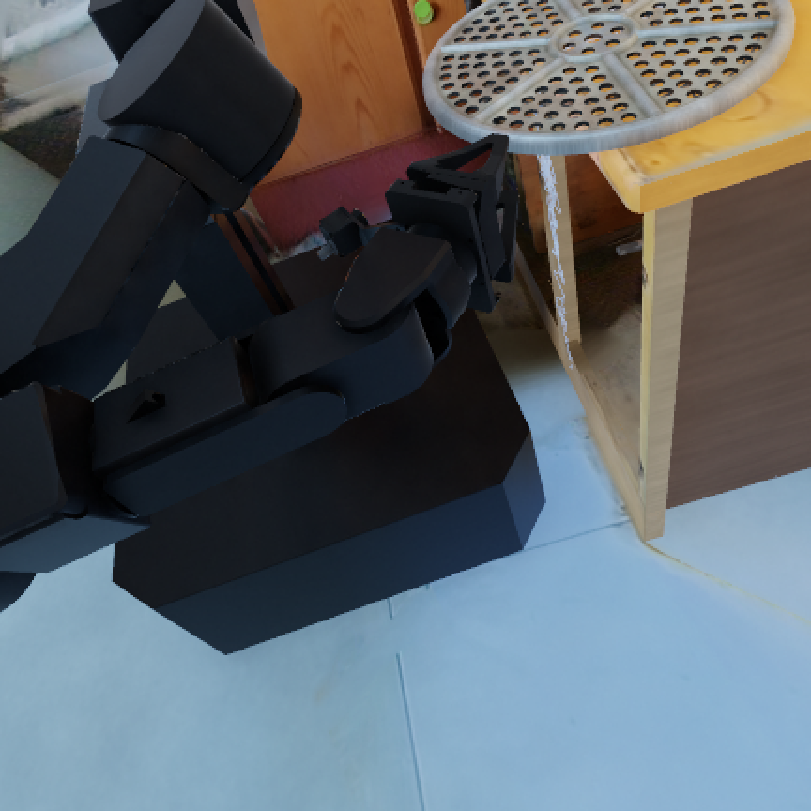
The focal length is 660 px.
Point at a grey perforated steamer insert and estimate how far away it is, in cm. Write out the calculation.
Pixel: (627, 81)
Opposite edges: (422, 91), (793, 17)
Apparent size = √((793 − 422)² + (91 − 17)²) = 378 px
Real size ≈ 29.8 cm
Depth = focal length × real size ÷ apparent size = 660 × 29.8 ÷ 378 = 52.0 cm
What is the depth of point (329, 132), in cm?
141.6
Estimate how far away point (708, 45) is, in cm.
52.4
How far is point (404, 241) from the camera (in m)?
0.422
